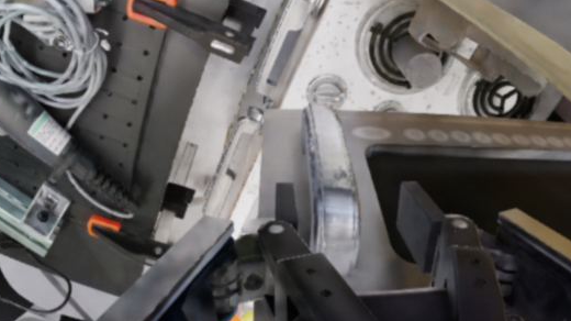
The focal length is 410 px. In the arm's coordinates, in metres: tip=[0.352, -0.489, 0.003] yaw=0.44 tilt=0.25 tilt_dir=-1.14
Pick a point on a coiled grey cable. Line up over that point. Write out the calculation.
Coiled grey cable: pixel (90, 79)
Going straight down, the gripper lands at: (329, 116)
Gap right in the picture ≈ -0.186 m
Gap up in the picture ≈ -0.014 m (measured in the arm's xy plane; from this camera angle, the point appears above the landing spot)
Picture right, in the arm's axes = (cos(yaw), sin(yaw)) = (cos(0.44), sin(0.44)) = (0.905, 0.426)
Picture up, in the arm's axes = (-sin(yaw), cos(yaw)) = (-0.426, 0.905)
Move = gap right × picture right + gap up × picture up = -0.186 × (0.905, 0.426) + (-0.014) × (-0.426, 0.905) = (-0.162, -0.092) m
Target = tip + move = (0.352, -0.489) + (-0.162, -0.092) = (0.190, -0.581) m
Length of the move = √((-0.162)² + (-0.092)²) = 0.186 m
Lined up already (within 0.02 m)? 0.186 ≥ 0.02, so no
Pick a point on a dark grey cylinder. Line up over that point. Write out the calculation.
Dark grey cylinder: pixel (414, 59)
Going straight down, the gripper lands at: (329, 116)
Gap right in the picture ≈ 0.117 m
Gap up in the picture ≈ -0.037 m (measured in the arm's xy plane; from this camera angle, the point appears above the landing spot)
Picture right, in the arm's axes = (cos(yaw), sin(yaw)) = (cos(0.44), sin(0.44)) = (0.905, 0.426)
Picture up, in the arm's axes = (-sin(yaw), cos(yaw)) = (-0.426, 0.905)
Move = gap right × picture right + gap up × picture up = 0.117 × (0.905, 0.426) + (-0.037) × (-0.426, 0.905) = (0.122, 0.016) m
Target = tip + move = (0.352, -0.489) + (0.122, 0.016) = (0.474, -0.473) m
Length of the move = √(0.122² + 0.016²) = 0.123 m
Lined up already (within 0.02 m)? 0.123 ≥ 0.02, so no
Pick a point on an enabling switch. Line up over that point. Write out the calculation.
Enabling switch: pixel (43, 136)
Going straight down, the gripper lands at: (329, 116)
Gap right in the picture ≈ -0.247 m
Gap up in the picture ≈ -0.065 m
Picture right, in the arm's axes = (cos(yaw), sin(yaw)) = (cos(0.44), sin(0.44)) = (0.905, 0.426)
Picture up, in the arm's axes = (-sin(yaw), cos(yaw)) = (-0.426, 0.905)
Move = gap right × picture right + gap up × picture up = -0.247 × (0.905, 0.426) + (-0.065) × (-0.426, 0.905) = (-0.196, -0.164) m
Target = tip + move = (0.352, -0.489) + (-0.196, -0.164) = (0.156, -0.653) m
Length of the move = √((-0.196)² + (-0.164)²) = 0.256 m
Lined up already (within 0.02 m)? 0.256 ≥ 0.02, so no
